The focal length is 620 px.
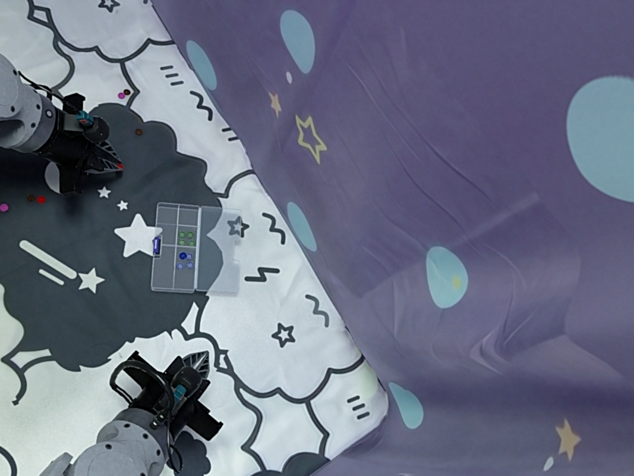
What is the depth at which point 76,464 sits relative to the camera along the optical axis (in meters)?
0.59

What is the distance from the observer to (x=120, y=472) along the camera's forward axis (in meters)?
0.61

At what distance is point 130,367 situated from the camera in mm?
756

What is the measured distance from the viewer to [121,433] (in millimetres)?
651

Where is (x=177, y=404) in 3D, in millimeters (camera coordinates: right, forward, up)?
(-158, 703, -189)

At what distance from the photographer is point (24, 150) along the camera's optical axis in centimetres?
76.5

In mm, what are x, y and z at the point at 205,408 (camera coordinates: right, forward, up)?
(-138, 766, -210)

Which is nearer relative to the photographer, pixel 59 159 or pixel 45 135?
pixel 45 135

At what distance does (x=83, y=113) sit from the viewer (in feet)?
2.48

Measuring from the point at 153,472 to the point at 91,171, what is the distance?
42.3cm

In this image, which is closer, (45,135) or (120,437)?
(120,437)

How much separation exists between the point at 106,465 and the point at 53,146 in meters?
0.40

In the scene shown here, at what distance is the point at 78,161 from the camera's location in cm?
81.9

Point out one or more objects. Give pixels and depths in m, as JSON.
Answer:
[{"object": "clear storage box", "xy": [211, 259], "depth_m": 0.936}]

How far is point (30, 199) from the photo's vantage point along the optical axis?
90.4 cm

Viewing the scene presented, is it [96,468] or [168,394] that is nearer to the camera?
[96,468]

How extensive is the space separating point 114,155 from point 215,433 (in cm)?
42.3

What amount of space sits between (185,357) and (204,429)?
9.6 centimetres
